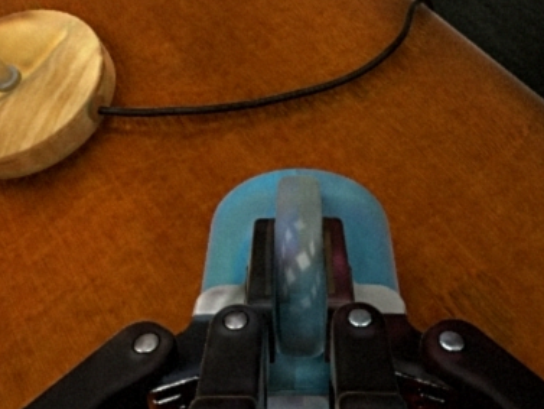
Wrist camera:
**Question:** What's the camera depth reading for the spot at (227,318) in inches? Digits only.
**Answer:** 4.1

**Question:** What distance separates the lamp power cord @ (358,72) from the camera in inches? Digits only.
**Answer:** 12.1

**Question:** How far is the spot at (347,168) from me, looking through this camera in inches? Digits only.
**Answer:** 11.3

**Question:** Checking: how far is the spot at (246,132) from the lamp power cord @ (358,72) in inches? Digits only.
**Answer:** 3.3

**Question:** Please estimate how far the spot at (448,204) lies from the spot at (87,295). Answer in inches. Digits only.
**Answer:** 8.1

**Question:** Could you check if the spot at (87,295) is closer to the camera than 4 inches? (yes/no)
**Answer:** No.

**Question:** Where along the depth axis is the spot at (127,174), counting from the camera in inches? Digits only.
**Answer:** 11.4

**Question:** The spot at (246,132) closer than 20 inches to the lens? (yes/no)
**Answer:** Yes.

